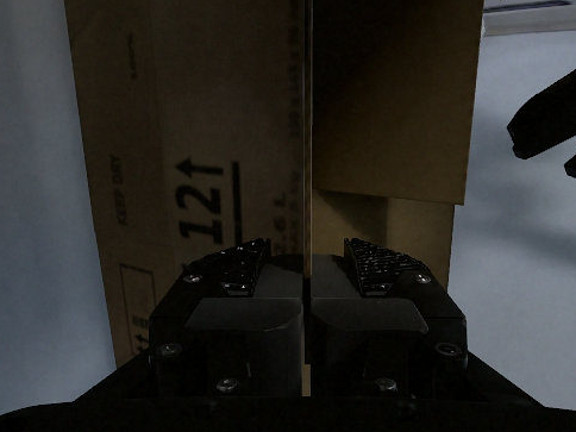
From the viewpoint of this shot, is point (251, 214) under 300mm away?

yes

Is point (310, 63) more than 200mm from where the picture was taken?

no

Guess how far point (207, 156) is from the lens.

237mm

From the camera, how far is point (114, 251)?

303mm

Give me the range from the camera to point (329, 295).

120mm

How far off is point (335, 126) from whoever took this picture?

198mm

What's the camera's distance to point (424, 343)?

95mm

